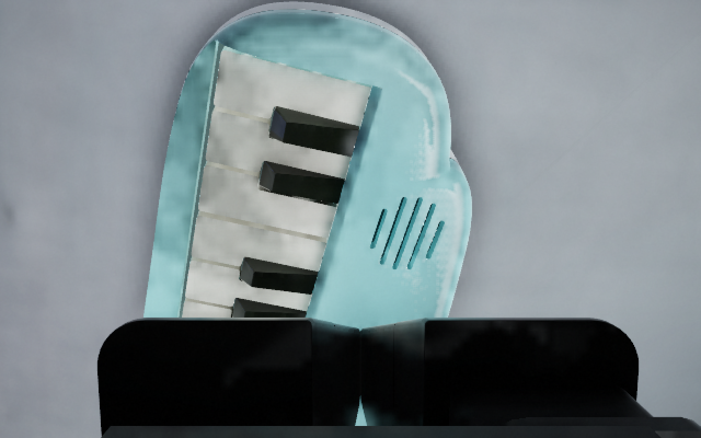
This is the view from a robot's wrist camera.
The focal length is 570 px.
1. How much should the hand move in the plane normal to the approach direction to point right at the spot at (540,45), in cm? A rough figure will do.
Move the gripper 5cm to the right and 8cm up.
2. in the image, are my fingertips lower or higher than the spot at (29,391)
The fingertips are higher in the image.
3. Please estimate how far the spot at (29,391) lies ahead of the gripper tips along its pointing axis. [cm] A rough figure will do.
It's 6cm.
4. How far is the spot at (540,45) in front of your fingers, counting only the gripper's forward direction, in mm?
It's 16mm.
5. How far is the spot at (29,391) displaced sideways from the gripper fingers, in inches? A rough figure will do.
Should be 5in to the left.
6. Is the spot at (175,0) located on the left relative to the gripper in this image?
Yes.
